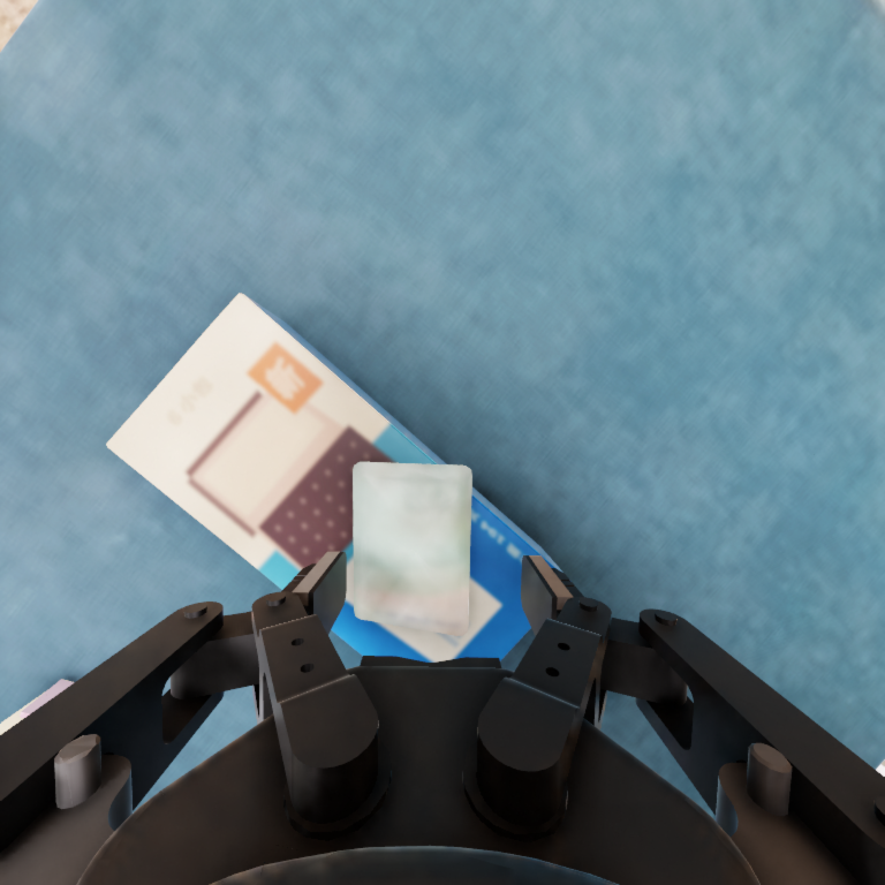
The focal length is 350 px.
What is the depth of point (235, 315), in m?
0.16
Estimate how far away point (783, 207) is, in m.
0.21
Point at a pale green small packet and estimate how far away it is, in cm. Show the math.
Position in the image: (395, 507)
Edges: (408, 628), (412, 463)
Apparent span = √((412 − 408)² + (628 − 463)²) = 165 px
Real span ≈ 8.0 cm
Distance from the camera = focal length × real span ÷ apparent span = 350 × 8.0 ÷ 165 = 17.0 cm
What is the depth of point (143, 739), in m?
0.07
